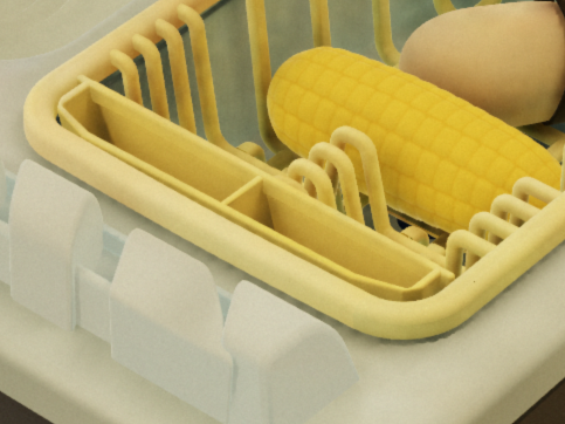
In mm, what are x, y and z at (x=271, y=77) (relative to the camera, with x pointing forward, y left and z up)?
(816, 3, 36)

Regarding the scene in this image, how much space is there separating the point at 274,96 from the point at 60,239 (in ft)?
0.398

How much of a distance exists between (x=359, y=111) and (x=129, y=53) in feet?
0.198

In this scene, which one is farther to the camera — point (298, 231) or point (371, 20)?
point (371, 20)

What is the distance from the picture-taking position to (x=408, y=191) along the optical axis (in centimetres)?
76.2

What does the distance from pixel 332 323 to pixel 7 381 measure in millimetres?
74

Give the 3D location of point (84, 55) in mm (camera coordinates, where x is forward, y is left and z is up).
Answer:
(751, 49, 39)

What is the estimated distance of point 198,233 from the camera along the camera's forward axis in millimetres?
701

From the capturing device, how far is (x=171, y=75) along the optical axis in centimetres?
78.0

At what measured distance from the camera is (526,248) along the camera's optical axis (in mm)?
692

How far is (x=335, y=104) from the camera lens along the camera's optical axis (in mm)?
773

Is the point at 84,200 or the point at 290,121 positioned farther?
the point at 290,121

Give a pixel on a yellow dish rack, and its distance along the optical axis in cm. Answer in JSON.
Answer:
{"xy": [264, 217], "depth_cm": 72.2}

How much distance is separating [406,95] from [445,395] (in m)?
0.124

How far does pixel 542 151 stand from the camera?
0.757 metres

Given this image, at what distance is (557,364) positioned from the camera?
2.234ft

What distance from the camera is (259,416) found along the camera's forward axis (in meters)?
0.652

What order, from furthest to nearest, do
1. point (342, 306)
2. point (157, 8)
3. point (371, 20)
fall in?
point (371, 20) → point (157, 8) → point (342, 306)
